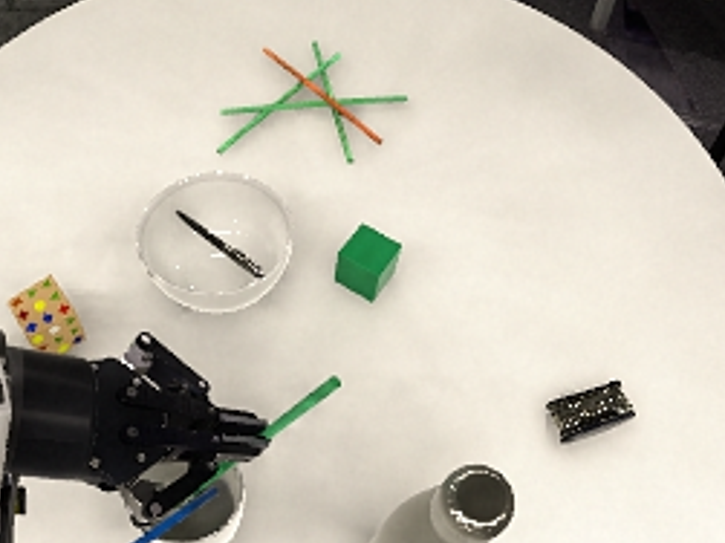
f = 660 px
Give me the range from the camera to the patterned cube located at x=38, y=322. Use cm. Digits only.
57
Work out how far the green cube located at x=368, y=252 is from the camera's viewpoint. Use cm. Digits only.
67
i need the depth for the spot at pixel x=270, y=246
Use cm. Digits only.
69
How much distance lies between the green cube located at x=368, y=252 and the spot at pixel x=576, y=388, point to point (cm)? Digits only.
26
Distance of the spot at pixel x=145, y=168 from the lens (cm)? Digits only.
77
